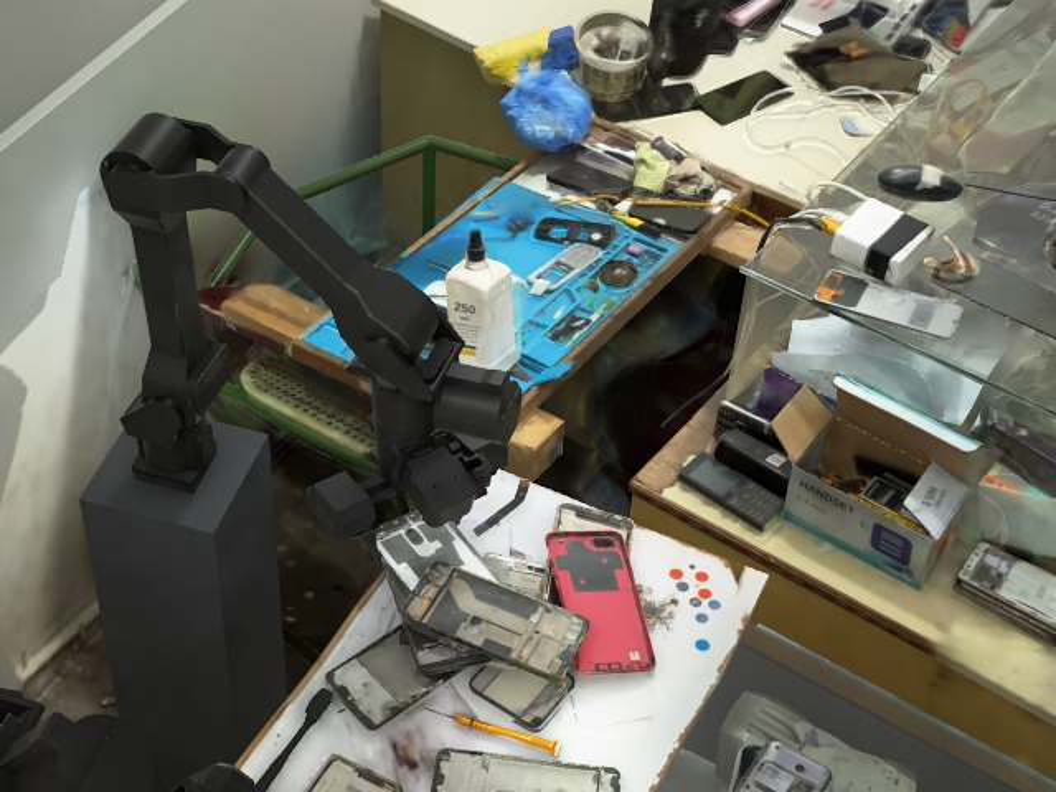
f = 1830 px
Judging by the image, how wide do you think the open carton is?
0.24 m.

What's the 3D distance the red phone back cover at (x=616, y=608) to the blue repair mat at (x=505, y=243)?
1.04 m.

